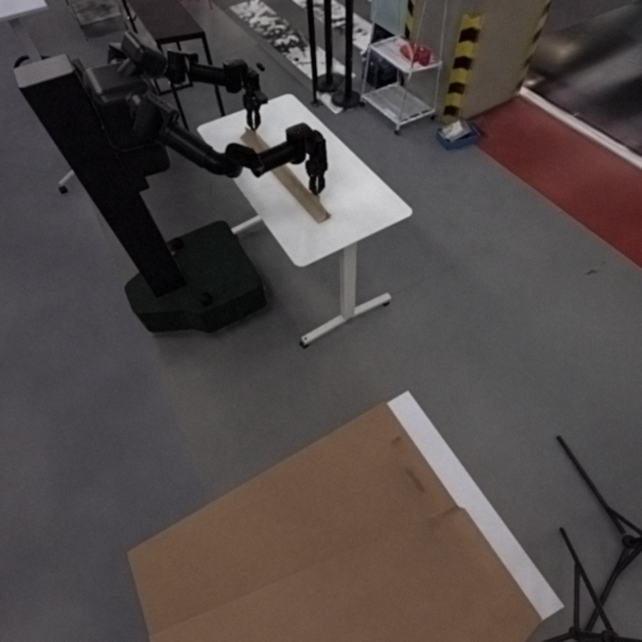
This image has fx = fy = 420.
How far does the camera sit from the tripod at pixel (588, 636)? (in m)
1.46 meters

Please tell me whether the long tan towel at pixel (295, 188) or the rack at pixel (403, 104) is farther from the camera.
the rack

As seen in the photo, which lies farther from the camera: point (415, 149) or point (170, 460)?
point (415, 149)

Is it point (95, 75) or point (592, 304) that's farther from the camera?
point (592, 304)

In terms of depth, which comes first from the camera: point (406, 170) or point (103, 594)?
point (103, 594)

Compute the depth of point (267, 406) in camera coordinates. (in m)
2.22 meters

